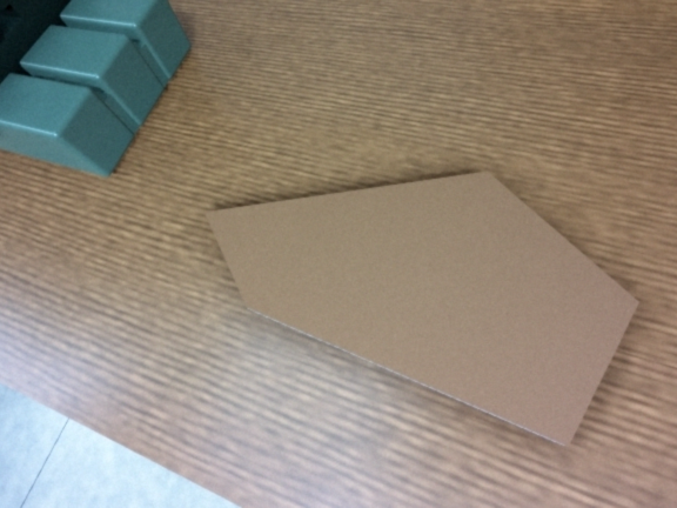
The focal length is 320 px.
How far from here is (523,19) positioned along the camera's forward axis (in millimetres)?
111

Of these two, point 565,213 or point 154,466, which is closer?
point 565,213

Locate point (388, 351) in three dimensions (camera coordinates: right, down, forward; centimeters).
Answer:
(1.1, 2.2, 7.2)

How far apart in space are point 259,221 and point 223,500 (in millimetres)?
852

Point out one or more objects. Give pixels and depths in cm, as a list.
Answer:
- cardboard scrap [435, 265]: 7.8 cm

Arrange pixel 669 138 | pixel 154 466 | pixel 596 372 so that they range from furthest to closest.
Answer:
pixel 154 466 > pixel 669 138 > pixel 596 372

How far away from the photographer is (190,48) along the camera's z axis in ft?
0.398

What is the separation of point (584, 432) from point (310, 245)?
7.1cm

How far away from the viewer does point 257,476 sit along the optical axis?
0.228ft

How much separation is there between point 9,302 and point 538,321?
5.57 inches

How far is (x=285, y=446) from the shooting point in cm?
7.1

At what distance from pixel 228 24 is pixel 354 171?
0.087 meters

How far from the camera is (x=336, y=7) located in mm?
122

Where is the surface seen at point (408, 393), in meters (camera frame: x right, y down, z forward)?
(0.015, 0.032, 0.073)

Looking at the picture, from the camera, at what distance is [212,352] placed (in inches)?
3.14

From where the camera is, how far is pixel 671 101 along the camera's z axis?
9.5 cm

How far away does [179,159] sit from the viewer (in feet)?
0.337
